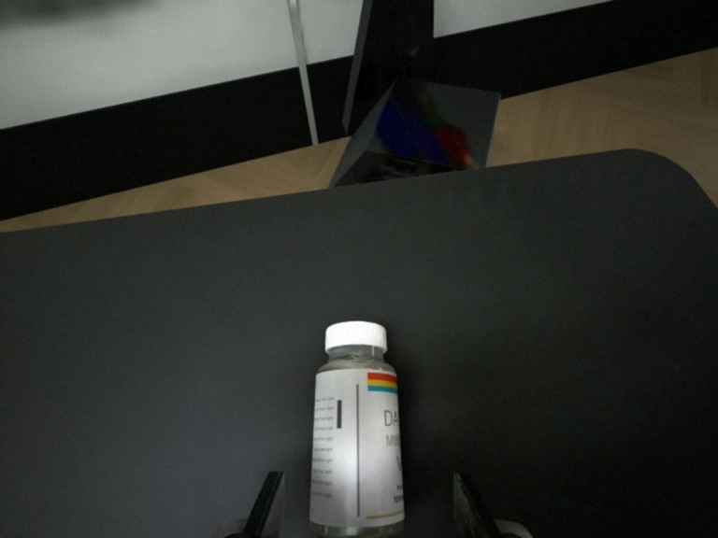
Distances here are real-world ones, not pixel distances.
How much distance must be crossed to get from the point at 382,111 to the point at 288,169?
49.6 centimetres

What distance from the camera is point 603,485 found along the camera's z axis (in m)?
0.206

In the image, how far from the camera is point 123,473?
0.697 feet

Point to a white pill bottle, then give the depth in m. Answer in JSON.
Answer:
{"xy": [358, 408], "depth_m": 0.181}

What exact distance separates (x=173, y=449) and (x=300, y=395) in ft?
0.283

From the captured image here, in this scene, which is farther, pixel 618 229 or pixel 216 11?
pixel 216 11

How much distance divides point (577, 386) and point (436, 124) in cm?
80.5

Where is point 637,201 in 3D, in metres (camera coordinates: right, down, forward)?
(0.248, -0.060, 0.301)

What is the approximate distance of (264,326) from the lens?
0.833 ft

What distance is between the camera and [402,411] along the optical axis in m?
0.226

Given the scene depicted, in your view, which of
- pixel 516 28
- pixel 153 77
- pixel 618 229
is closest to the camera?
pixel 618 229

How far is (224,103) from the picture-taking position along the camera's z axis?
108.5 centimetres

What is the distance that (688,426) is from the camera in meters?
0.220

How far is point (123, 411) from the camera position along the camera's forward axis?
9.00 inches

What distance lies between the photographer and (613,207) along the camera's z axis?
0.979 ft

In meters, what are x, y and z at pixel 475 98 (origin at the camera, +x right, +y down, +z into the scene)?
(0.320, -0.469, 0.928)

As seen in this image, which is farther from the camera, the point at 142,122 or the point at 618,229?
the point at 142,122

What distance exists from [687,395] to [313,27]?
114.9 centimetres
